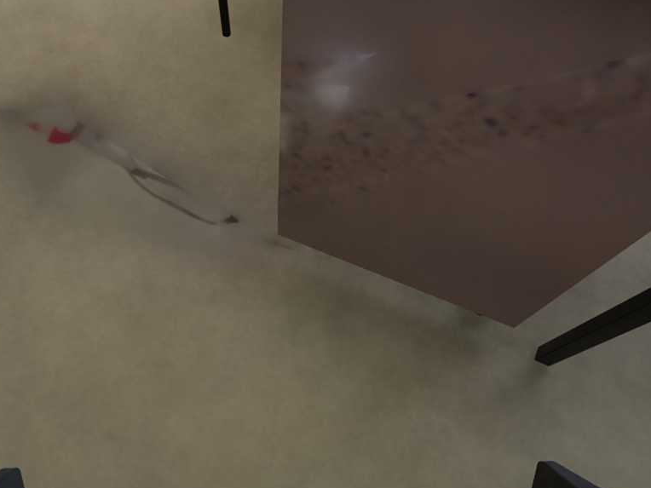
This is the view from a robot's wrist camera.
point <404, 16> depth	20.9 inches
point-to-point distance point <392, 275>–point <108, 27>	37.2 inches
far object point <108, 27> vs point <392, 275>	Point <108, 27>
point <194, 458> to point <498, 462> straight line	21.2 inches
point <498, 462> z-depth	37.7 inches
distance camera to point <194, 458>	36.0 inches
point <249, 479> z distance from camera	35.7 inches
point <287, 358> depth estimate	39.4 inches
